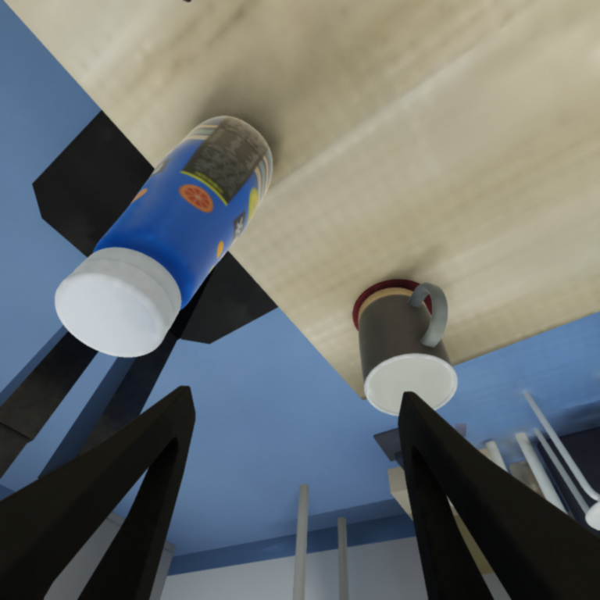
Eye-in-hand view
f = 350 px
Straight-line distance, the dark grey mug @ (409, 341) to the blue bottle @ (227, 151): 0.201 m.
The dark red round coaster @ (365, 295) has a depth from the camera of 0.376 m.
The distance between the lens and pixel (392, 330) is 0.310 m.
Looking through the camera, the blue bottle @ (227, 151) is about 0.218 m away.
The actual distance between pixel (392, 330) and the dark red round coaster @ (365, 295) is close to 0.074 m.
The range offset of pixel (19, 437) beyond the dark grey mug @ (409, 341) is 0.069 m.
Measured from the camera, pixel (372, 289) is 0.371 m away.
